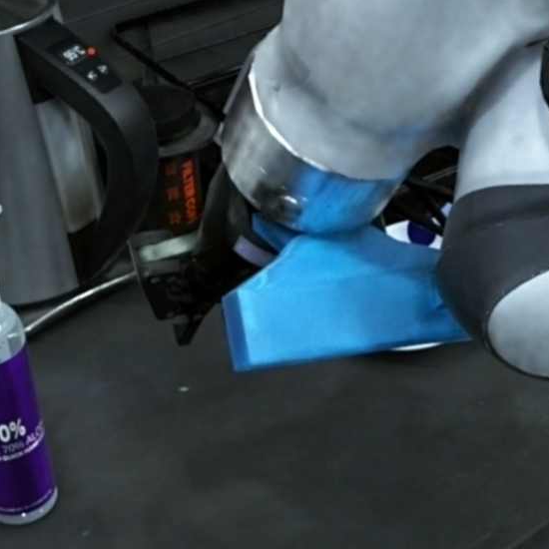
For this image, determine the depth of the purple pump bottle @ <11, 462>. Answer in inches. Answer: 29.0 inches
What's the z-distance of the black dish rack @ <220, 83> from the camera (inches)? Answer: 47.6 inches
Taking pixel <209, 220> as the reference, how far behind it is pixel <50, 543> in depth (inches)? Answer: 5.8 inches
I want to know how far pixel <509, 466> is from the camera. Answer in inches. Answer: 31.4 inches
Would you say pixel <261, 194> is behind pixel <67, 37>, depth-wise, from the camera's view? Write 1 for yes and 0 for no. Answer: 0
How far does the camera sit from pixel <47, 363> (inches)? Answer: 35.9 inches
Tell me how far into the scene pixel <374, 446> sits, measured from the camera. Answer in inches. Answer: 32.3 inches
